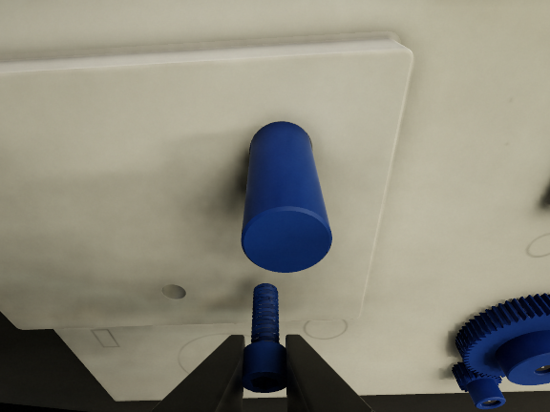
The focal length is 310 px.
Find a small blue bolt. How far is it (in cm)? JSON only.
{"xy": [258, 369], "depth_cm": 7.6}
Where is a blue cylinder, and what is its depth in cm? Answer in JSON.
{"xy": [284, 191], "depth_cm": 5.5}
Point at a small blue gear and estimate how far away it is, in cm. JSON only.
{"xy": [479, 382], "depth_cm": 17.2}
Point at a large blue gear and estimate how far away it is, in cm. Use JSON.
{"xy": [493, 342], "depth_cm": 15.1}
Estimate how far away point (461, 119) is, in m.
0.093
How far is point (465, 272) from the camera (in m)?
0.134
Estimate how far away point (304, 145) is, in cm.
7.3
